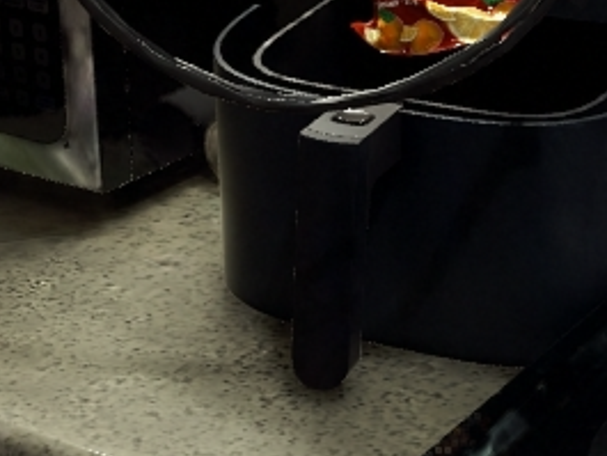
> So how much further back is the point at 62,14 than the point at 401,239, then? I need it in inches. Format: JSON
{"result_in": 6}
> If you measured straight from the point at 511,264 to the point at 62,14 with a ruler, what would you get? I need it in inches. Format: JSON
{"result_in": 13}
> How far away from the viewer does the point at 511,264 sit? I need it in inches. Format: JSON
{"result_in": 33}
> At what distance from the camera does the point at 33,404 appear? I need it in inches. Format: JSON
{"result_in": 33}
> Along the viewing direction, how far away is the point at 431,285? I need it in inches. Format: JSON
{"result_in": 34}
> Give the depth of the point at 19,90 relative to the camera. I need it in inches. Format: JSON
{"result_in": 41}
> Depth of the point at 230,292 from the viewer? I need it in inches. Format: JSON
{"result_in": 38}
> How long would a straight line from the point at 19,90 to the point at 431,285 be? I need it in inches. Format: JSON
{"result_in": 13}
